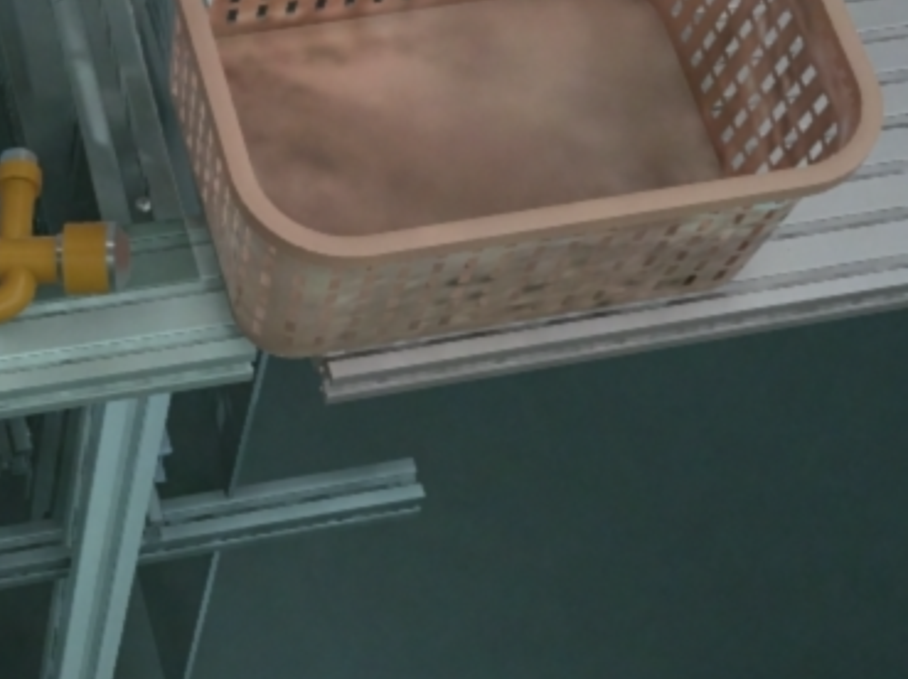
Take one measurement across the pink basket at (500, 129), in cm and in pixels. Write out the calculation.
Real size ≈ 35.3 cm
Edges: (176, 118), (846, 6)
Size in the image = sqrt((846 - 176)^2 + (118 - 6)^2) = 679 px
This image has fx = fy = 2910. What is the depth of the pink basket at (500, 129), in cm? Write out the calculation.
Distance from the camera = focal length * real size / size in the image = 2910 * 35.3 / 679 = 151.3 cm
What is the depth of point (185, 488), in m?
2.01
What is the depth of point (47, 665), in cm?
201.3
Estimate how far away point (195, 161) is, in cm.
158.0
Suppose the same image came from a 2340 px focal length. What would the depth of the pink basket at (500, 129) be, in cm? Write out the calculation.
Distance from the camera = focal length * real size / size in the image = 2340 * 35.3 / 679 = 121.7 cm
